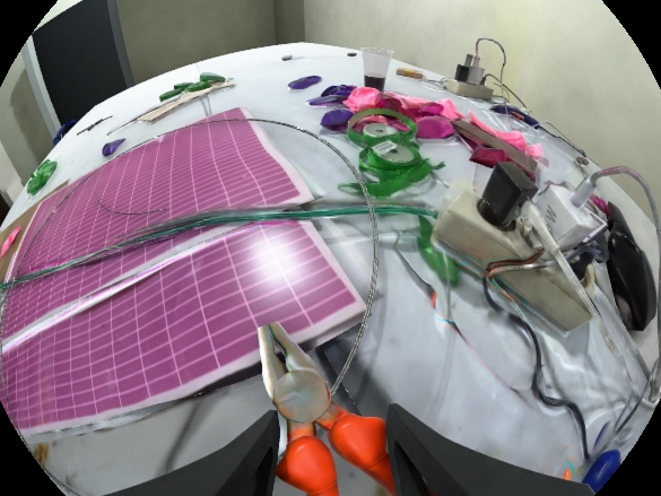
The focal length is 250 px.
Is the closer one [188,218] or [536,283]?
[536,283]

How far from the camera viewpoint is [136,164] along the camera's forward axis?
0.297 m

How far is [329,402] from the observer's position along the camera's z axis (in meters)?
0.086

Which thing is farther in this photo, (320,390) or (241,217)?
(241,217)

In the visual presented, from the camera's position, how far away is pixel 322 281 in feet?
0.529

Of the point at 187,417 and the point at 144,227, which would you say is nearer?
the point at 187,417

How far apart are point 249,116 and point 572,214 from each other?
1.371 ft

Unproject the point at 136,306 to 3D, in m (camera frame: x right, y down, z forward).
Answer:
(-0.155, 0.048, 0.155)

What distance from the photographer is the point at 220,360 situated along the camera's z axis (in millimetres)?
128

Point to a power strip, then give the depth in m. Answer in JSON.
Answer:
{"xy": [476, 84], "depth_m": 0.518}

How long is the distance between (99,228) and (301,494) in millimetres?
326

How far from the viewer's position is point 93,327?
0.464 ft

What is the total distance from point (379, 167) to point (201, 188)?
188 millimetres

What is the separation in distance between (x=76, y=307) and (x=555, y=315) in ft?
1.408

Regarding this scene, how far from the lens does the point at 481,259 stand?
0.177 metres

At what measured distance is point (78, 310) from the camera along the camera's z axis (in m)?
0.149

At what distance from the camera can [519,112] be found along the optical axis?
1.470 feet

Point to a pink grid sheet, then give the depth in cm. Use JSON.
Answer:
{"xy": [75, 364], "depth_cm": 11.7}

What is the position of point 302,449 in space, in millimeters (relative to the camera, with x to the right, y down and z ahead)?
(-10, 70, 68)
